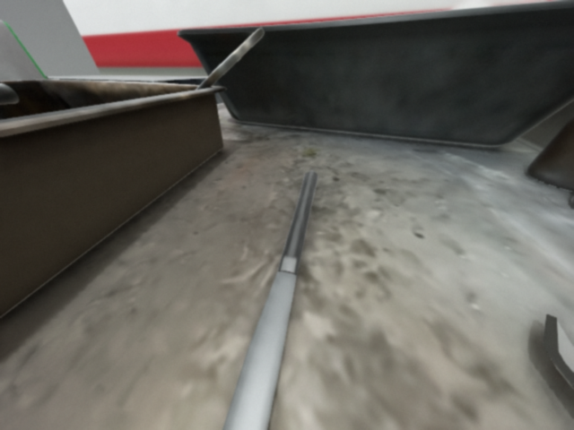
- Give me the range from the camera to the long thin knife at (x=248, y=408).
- Seen from the camera, the long thin knife at (x=248, y=408) lies at a depth of 2.3 in.
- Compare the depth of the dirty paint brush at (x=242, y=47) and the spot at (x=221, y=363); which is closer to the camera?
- Of the two, the dirty paint brush at (x=242, y=47) and the spot at (x=221, y=363), the one nearest the camera is the spot at (x=221, y=363).
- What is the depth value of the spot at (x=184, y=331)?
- The camera sees the spot at (x=184, y=331) at a depth of 3.1 in.
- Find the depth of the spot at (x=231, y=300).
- The spot at (x=231, y=300) lies at roughly 3.5 in from the camera.
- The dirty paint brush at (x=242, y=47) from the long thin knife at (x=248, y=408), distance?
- The segment joining the dirty paint brush at (x=242, y=47) and the long thin knife at (x=248, y=408) has a length of 11.4 in.
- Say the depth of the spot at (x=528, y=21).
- The spot at (x=528, y=21) lies at roughly 6.5 in from the camera.
